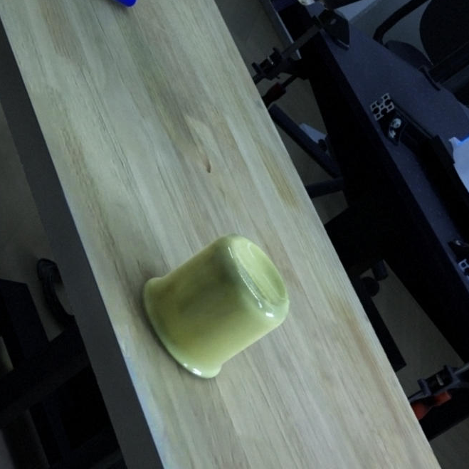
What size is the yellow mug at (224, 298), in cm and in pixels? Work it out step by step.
Actual size ≈ 11.8 cm
Edges: (159, 342), (274, 266)
Size in pixels = √((274 − 159)² + (342 − 266)²) = 138 px
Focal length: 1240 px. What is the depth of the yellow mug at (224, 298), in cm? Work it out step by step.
Depth = focal length × actual size ÷ size in pixels = 1240 × 11.8 ÷ 138 = 106.0 cm
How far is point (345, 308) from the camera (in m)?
1.371
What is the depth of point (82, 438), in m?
1.841
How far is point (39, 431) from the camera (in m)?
1.852
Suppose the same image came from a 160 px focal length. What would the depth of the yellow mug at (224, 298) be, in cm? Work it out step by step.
Depth = focal length × actual size ÷ size in pixels = 160 × 11.8 ÷ 138 = 13.7 cm
